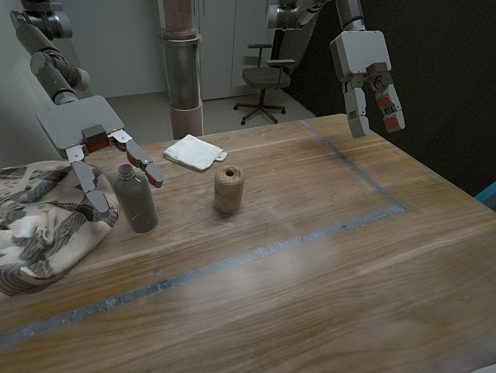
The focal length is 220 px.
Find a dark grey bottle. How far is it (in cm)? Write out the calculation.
Pixel: (142, 205)
Endpoints: (119, 205), (151, 191)
Size in the image = √((151 − 119)² + (205 − 191)²) = 35 px
Real size ≈ 6.6 cm
Depth = focal length × real size / size in the image = 220 × 6.6 / 35 = 41.5 cm
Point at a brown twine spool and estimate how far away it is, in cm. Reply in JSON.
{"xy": [230, 192], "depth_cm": 48.9}
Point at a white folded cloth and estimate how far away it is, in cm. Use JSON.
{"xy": [199, 159], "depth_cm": 66.9}
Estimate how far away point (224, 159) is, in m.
0.695
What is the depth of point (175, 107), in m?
0.984
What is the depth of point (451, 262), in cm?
46.1
